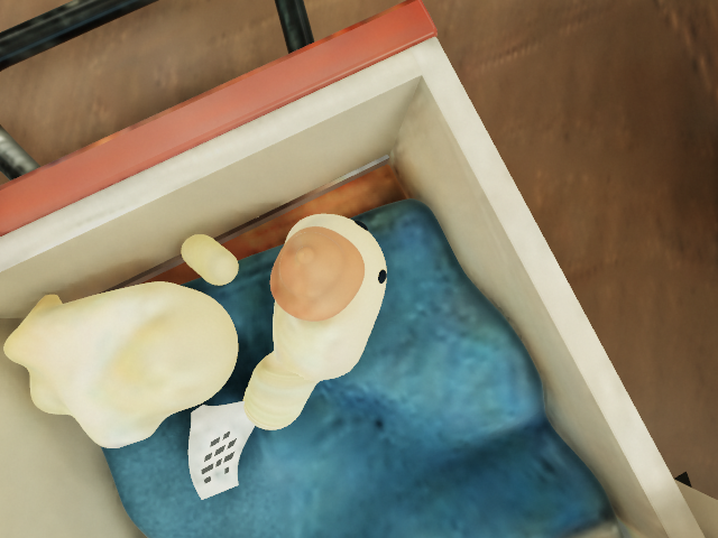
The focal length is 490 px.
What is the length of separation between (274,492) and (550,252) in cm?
8.3

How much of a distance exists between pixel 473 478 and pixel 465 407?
0.02 m

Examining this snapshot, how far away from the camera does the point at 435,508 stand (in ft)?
0.38

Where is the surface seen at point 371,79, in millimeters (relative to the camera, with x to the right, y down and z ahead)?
(2, -35, 91)

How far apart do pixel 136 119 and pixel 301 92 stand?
10.7 centimetres

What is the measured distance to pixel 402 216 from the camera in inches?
4.87

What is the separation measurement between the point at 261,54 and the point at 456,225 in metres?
0.11

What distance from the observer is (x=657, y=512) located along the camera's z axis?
88mm

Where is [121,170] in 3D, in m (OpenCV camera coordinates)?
(-0.042, -0.017, 0.087)

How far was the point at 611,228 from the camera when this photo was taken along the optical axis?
180mm

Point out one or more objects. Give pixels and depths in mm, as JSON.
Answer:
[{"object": "yellow plush toy", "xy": [140, 355], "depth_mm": 93}]

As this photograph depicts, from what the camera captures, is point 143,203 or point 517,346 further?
point 517,346

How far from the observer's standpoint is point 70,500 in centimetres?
10.1

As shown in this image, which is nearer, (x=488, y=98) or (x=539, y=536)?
(x=539, y=536)

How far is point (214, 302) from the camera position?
4.13 inches

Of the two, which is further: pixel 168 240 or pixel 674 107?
pixel 674 107

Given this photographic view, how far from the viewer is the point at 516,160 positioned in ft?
0.59

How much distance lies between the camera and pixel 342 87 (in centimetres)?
9.0
